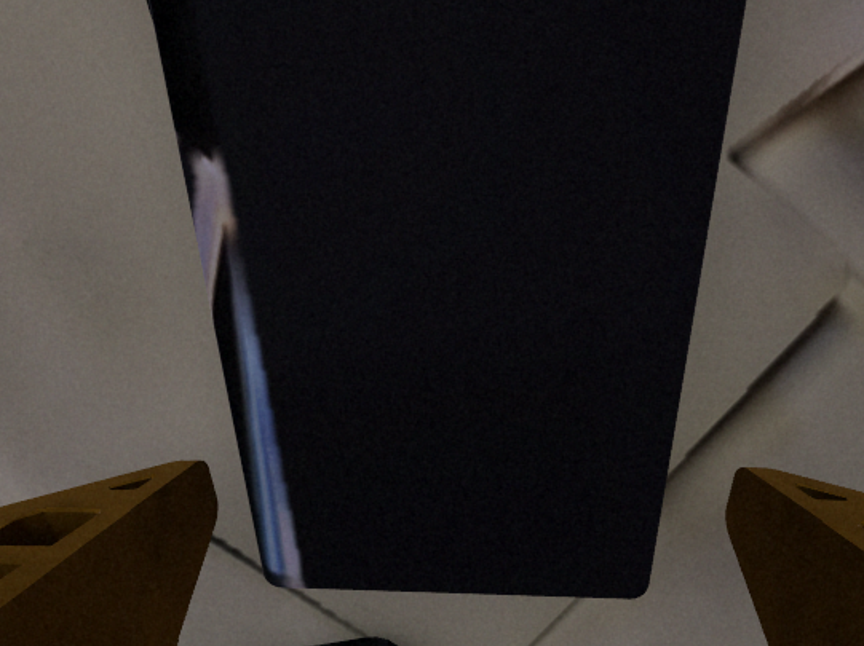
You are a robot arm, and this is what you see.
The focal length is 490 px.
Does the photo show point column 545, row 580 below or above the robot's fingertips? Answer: below
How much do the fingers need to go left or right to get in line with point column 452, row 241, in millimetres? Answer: 3 to the left
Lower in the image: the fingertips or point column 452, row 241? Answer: the fingertips
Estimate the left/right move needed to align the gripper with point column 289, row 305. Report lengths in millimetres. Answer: 32 to the left
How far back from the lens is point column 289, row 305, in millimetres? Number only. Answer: 90
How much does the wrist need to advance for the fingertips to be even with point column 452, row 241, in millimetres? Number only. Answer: 12
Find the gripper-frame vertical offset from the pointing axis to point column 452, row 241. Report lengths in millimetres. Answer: 43 up
